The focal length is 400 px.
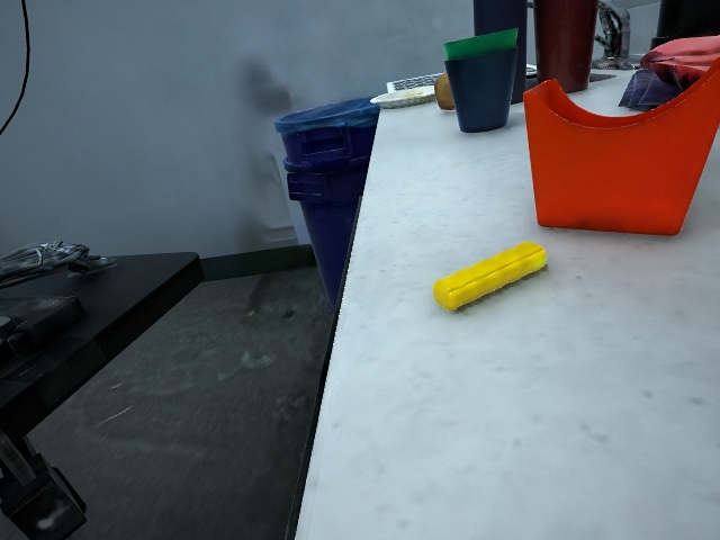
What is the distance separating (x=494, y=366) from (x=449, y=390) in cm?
1.8

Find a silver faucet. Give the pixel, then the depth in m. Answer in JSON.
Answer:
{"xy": [611, 47], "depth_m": 0.797}

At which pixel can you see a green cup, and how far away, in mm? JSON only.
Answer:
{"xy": [492, 43], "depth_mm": 408}

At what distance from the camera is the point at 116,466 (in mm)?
1252

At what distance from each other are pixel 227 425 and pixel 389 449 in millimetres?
1371

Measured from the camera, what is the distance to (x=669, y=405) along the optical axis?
10.5 cm

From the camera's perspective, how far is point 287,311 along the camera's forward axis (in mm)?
1904

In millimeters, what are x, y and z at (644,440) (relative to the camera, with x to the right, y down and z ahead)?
(69, 42, 98)

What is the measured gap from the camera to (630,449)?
0.10 m

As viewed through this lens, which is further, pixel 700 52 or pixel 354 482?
pixel 700 52

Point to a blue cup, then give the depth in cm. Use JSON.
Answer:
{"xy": [493, 87], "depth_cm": 43.0}

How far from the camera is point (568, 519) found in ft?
0.28

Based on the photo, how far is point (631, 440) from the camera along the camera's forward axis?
9.8 cm

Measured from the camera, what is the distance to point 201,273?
40.1cm

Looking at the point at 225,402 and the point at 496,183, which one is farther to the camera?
the point at 225,402

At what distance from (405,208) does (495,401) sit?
181mm

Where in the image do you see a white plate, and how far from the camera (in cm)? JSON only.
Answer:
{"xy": [387, 102], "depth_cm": 83.8}

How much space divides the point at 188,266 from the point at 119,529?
1.08m

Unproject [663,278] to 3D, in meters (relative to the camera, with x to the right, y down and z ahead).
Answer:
(0.117, 0.003, 0.154)

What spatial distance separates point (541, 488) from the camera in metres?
0.09

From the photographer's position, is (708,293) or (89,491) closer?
(708,293)
